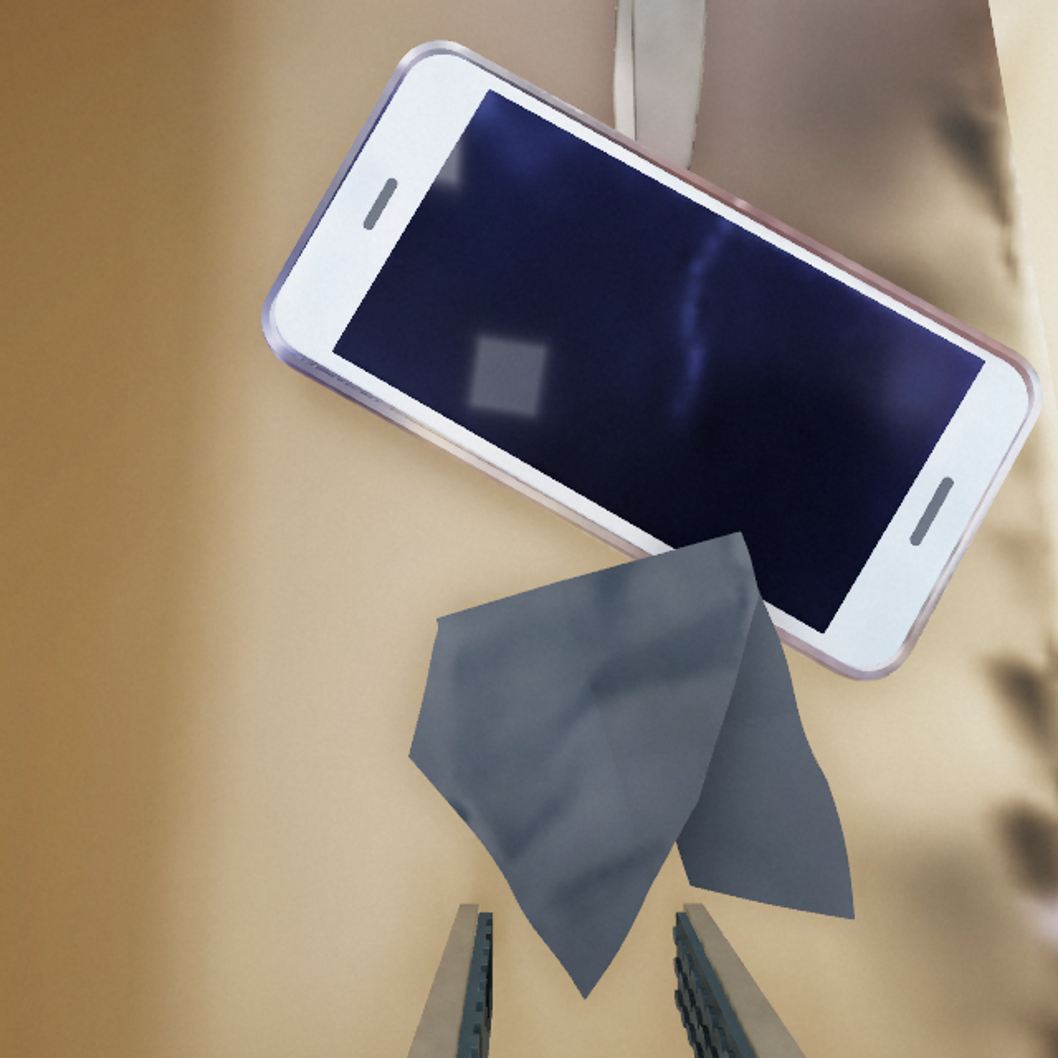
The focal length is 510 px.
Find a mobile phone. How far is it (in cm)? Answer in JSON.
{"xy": [673, 400], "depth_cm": 11.2}
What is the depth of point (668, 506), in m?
0.112
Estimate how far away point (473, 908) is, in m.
0.107
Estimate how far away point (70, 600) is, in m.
0.125
